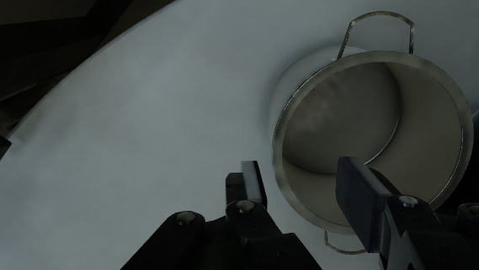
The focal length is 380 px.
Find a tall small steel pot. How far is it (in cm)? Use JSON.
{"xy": [312, 100], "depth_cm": 25.3}
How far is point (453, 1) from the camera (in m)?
0.23
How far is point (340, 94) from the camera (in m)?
0.25
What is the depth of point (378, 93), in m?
0.25
